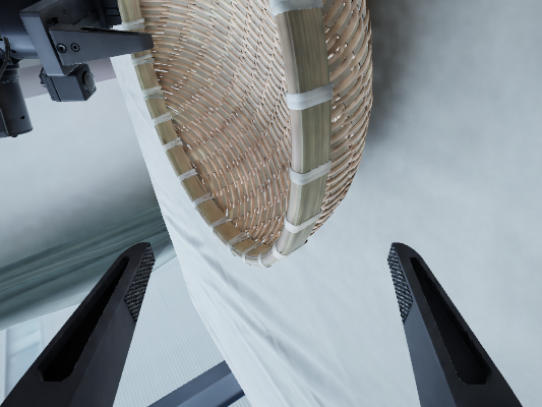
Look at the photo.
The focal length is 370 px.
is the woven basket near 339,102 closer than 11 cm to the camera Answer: Nope.
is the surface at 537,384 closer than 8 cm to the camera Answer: Nope.
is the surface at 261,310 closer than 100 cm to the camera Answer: Yep.
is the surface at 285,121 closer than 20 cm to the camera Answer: Nope.
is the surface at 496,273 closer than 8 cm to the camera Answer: Nope.
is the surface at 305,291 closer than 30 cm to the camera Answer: Nope.
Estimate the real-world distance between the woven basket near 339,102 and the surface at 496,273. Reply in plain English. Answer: In the real scene, the woven basket near 339,102 and the surface at 496,273 are separated by 12.7 cm, point to point.
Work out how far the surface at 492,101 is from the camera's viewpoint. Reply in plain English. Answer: From the viewpoint of this photo, the surface at 492,101 is 15.9 cm away.
